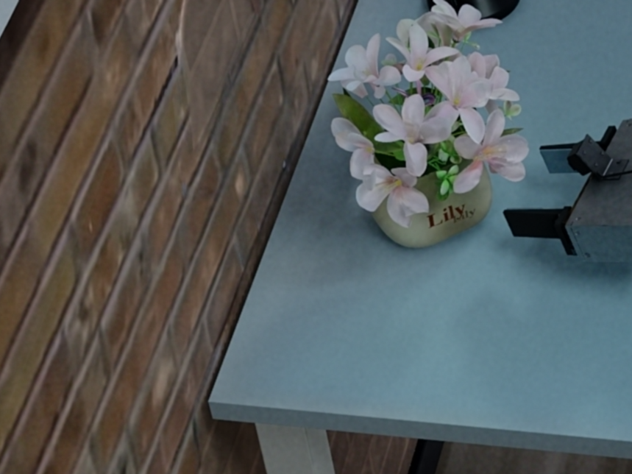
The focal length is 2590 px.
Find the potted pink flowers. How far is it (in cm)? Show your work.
Position in the image: (432, 198)
Edges: (398, 24), (471, 227)
Apparent span = √((471 - 398)² + (227 - 24)²) = 216 px
Real span ≈ 20.4 cm
Distance from the camera = focal length · real span / apparent span = 2590 · 20.4 / 216 = 244.6 cm
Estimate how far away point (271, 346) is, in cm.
238.8
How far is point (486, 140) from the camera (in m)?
2.339
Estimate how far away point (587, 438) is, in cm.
225.7
